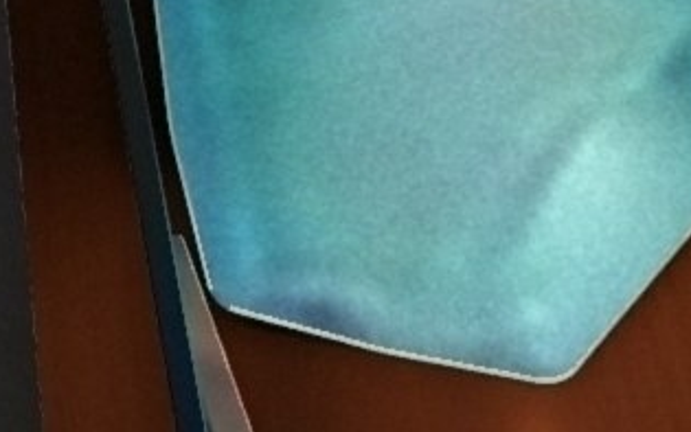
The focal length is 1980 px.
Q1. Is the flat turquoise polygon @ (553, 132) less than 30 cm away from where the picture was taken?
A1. nope

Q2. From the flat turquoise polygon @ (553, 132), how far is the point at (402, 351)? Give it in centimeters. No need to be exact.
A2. 6

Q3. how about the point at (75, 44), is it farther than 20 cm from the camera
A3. yep

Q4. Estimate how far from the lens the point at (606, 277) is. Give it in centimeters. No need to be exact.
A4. 42

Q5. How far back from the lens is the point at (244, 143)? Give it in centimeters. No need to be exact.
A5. 43

